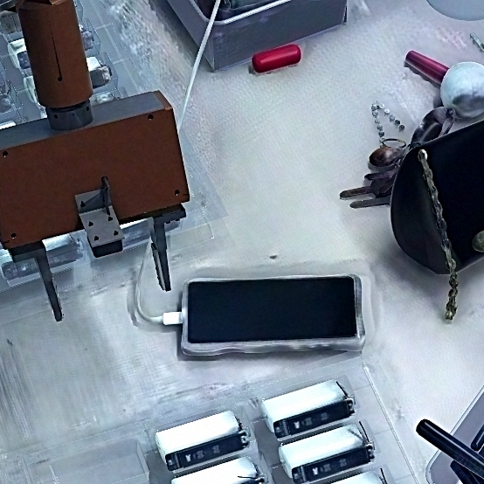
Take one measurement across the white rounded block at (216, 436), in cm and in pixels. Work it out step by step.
Actual size ≈ 7.7 cm
Edge pixels: (162, 453), (248, 426)
Size in pixels = sqrt((248 - 162)^2 + (453 - 426)^2) = 90 px
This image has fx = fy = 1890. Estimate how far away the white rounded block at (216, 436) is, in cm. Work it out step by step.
Distance = focal length * actual size / size in pixels = 1890 * 7.7 / 90 = 161.7 cm
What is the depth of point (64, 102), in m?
1.46
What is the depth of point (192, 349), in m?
1.66
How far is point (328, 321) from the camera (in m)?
1.68
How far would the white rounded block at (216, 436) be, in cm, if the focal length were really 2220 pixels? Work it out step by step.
Distance = focal length * actual size / size in pixels = 2220 * 7.7 / 90 = 189.9 cm
